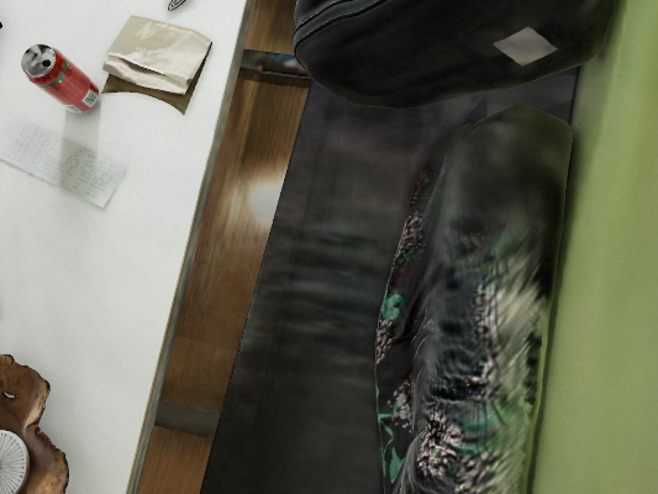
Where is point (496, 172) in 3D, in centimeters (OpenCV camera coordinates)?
(25.4, -11.3, 88.8)

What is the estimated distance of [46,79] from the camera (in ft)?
2.99

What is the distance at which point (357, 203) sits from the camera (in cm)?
111.5

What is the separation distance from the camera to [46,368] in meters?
0.93

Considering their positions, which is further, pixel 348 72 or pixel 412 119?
pixel 412 119

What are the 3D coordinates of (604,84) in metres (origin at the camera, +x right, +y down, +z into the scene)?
(0.379, -0.223, 0.806)

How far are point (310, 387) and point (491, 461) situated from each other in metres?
0.38

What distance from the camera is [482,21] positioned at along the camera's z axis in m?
0.81

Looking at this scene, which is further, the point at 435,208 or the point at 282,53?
the point at 282,53

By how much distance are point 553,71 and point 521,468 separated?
580 millimetres

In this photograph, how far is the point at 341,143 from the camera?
45.24 inches

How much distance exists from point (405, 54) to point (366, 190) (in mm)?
295

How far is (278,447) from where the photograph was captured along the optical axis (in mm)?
1039

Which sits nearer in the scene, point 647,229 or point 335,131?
point 647,229

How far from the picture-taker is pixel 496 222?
0.86m

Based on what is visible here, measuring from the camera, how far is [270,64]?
1.78 metres

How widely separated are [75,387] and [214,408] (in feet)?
2.40
